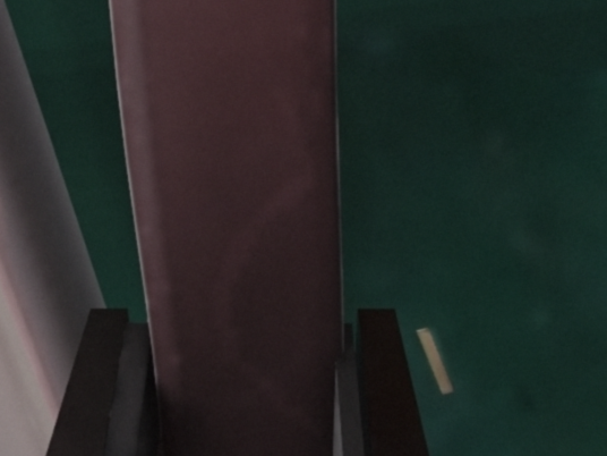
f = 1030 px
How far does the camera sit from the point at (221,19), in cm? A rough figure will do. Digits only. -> 9
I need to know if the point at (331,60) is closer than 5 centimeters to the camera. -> No.
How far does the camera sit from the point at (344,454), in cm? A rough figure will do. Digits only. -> 10
